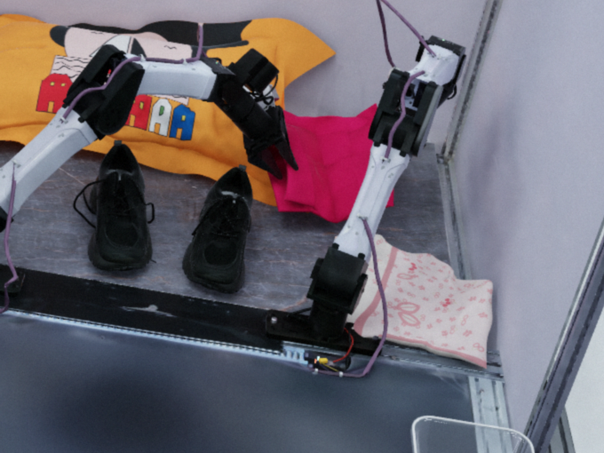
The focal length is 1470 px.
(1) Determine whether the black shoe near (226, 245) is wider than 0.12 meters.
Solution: no
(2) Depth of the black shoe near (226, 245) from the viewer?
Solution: 2.53 meters
